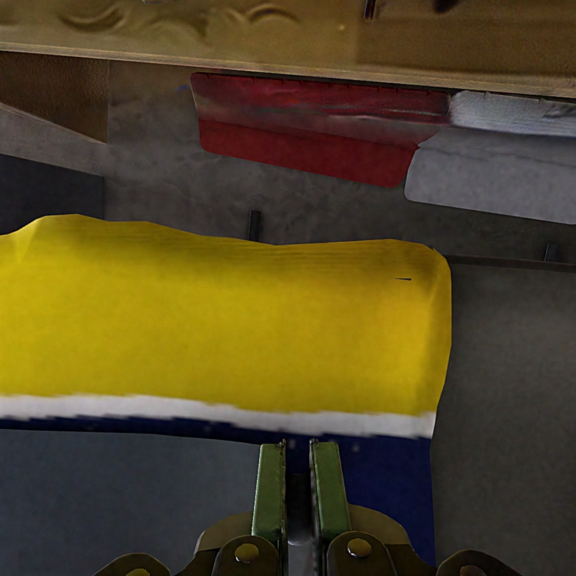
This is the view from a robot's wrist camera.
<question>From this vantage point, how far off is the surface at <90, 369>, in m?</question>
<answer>It's 0.135 m away.</answer>
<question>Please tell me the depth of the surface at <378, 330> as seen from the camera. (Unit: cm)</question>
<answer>It's roughly 13.2 cm from the lens.</answer>
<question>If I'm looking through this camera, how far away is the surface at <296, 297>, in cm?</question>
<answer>Around 13.0 cm.</answer>
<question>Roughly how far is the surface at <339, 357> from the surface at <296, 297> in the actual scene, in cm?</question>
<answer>About 2.4 cm, straight-line.</answer>
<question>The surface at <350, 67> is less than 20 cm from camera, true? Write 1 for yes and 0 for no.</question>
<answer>0</answer>
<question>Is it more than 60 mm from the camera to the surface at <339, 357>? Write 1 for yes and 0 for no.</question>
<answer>1</answer>
